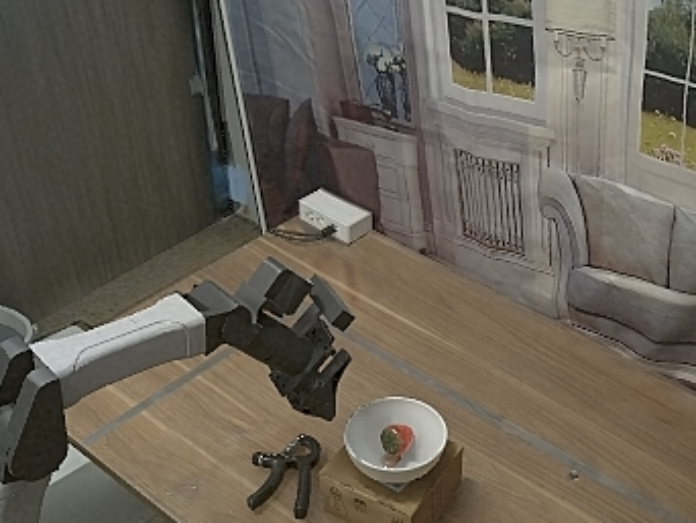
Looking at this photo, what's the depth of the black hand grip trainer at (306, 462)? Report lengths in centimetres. 148
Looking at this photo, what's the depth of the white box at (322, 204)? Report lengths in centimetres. 201
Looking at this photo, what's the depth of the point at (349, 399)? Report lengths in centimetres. 161
